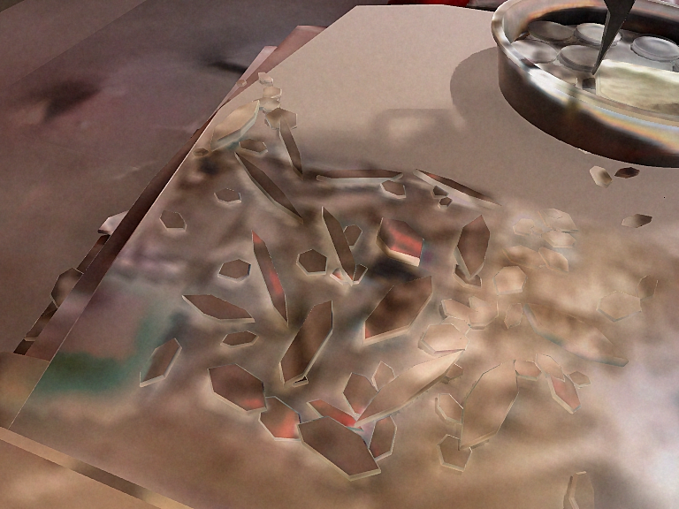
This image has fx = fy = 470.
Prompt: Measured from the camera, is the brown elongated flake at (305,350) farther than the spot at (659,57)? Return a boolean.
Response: False

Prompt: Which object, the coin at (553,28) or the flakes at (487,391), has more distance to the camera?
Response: coin

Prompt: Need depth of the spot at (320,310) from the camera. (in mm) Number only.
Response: 149

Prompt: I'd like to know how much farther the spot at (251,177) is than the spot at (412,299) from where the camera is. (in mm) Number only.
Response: 39

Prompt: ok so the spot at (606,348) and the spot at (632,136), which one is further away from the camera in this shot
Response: spot at (632,136)

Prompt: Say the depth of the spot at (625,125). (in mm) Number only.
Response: 198

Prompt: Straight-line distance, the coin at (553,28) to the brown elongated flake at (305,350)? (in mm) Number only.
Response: 244

